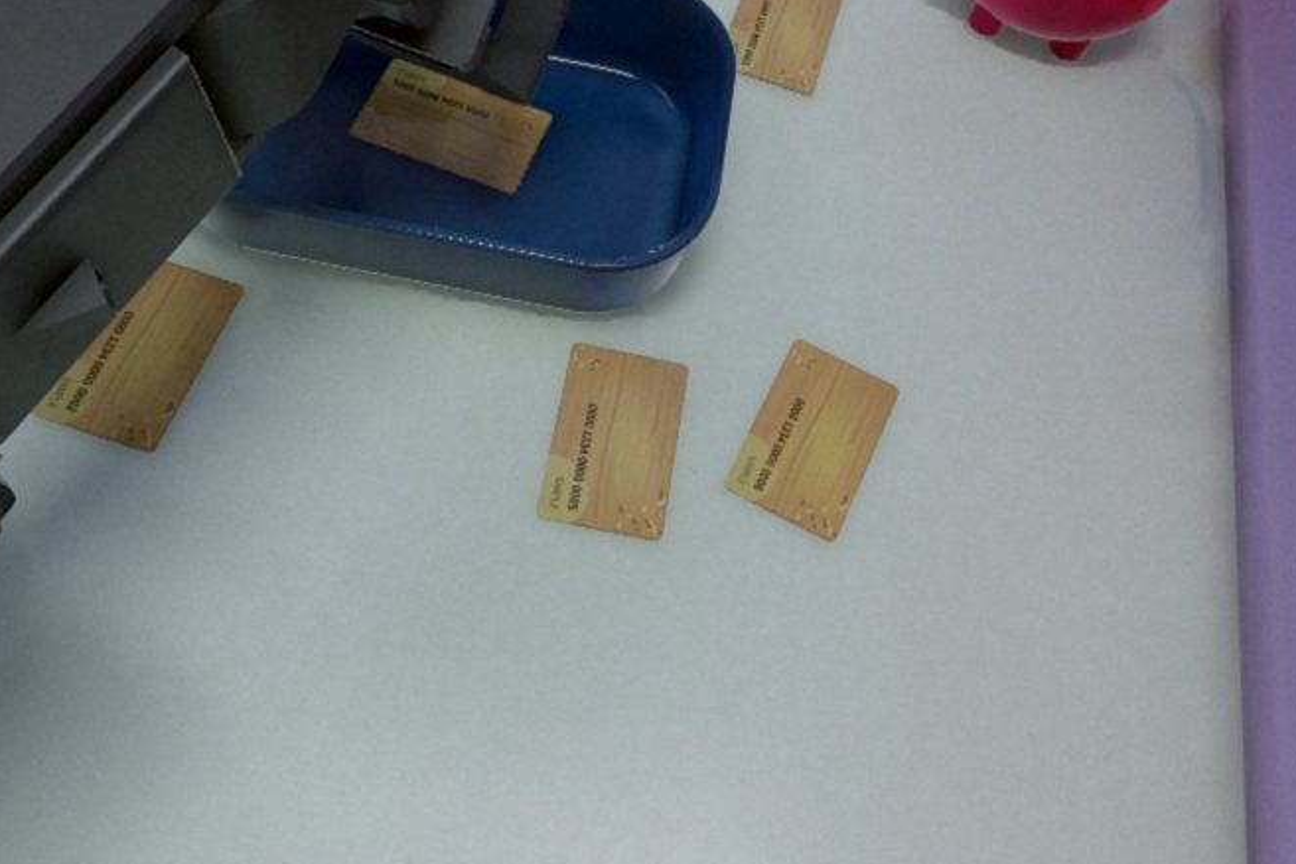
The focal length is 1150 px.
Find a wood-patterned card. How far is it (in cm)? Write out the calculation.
Location: (817, 486)
Opposite edges: (758, 412), (867, 466)
Apparent size = √((867 − 758)² + (466 − 412)²) = 122 px
Physical size ≈ 5.5 cm
Distance = focal length × physical size ÷ apparent size = 1150 × 5.5 ÷ 122 = 51.8 cm
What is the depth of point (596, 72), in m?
0.601
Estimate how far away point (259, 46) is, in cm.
30.3
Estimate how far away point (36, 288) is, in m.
0.275
